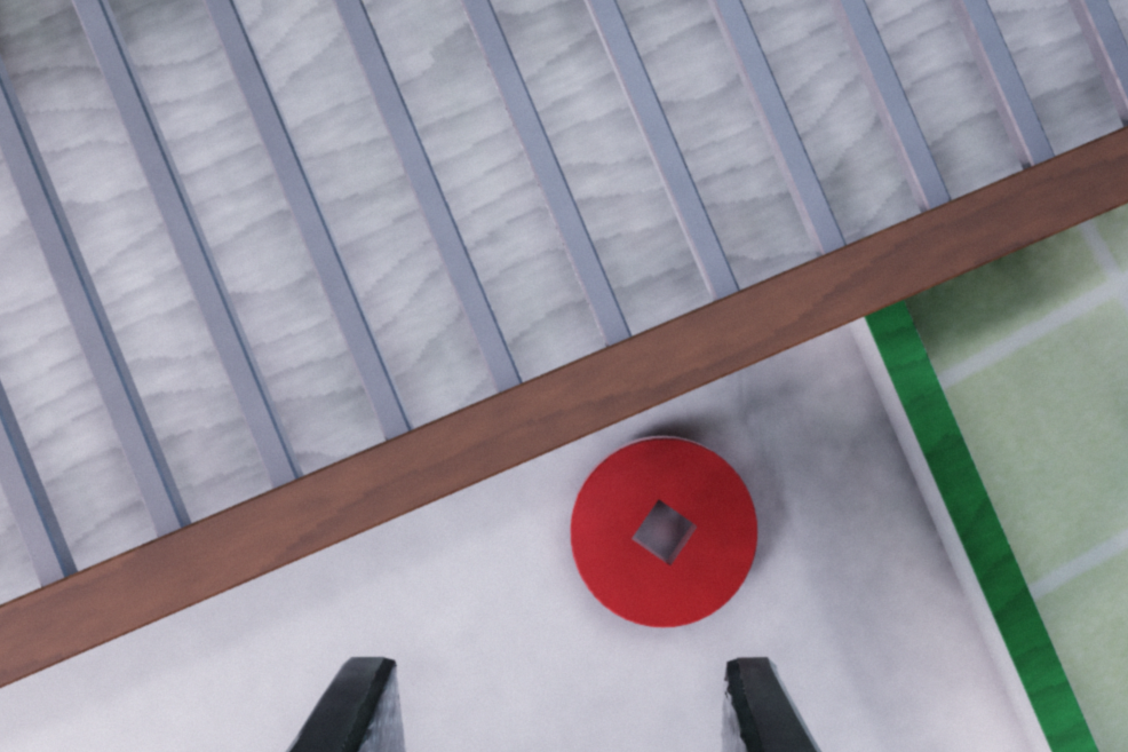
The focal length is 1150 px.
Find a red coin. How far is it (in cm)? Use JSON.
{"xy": [637, 571], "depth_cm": 18.3}
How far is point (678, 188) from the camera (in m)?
0.127
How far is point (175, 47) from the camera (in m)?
0.157
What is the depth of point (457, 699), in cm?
18.5
